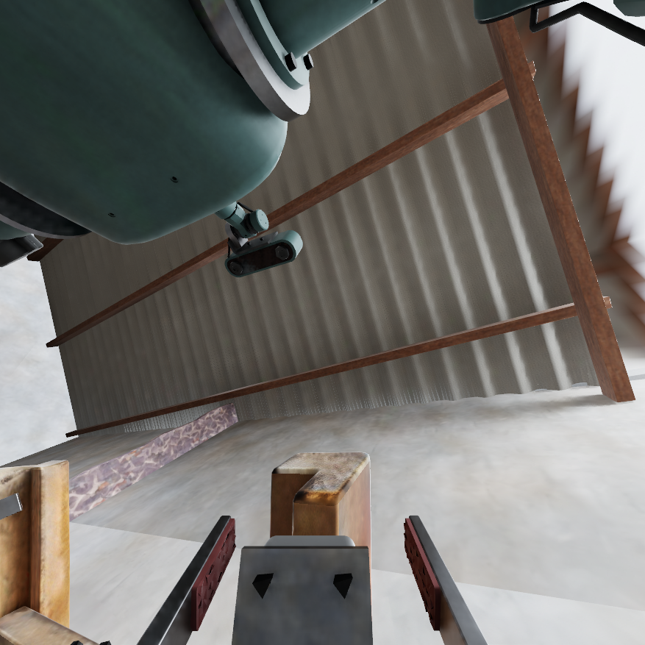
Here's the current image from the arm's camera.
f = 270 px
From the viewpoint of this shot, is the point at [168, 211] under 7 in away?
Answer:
no
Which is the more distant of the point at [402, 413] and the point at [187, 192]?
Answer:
the point at [402, 413]
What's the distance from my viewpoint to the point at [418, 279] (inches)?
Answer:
around 67.0 in
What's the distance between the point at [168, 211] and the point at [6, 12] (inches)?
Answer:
around 6.4 in
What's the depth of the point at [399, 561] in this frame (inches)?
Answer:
around 24.6 in
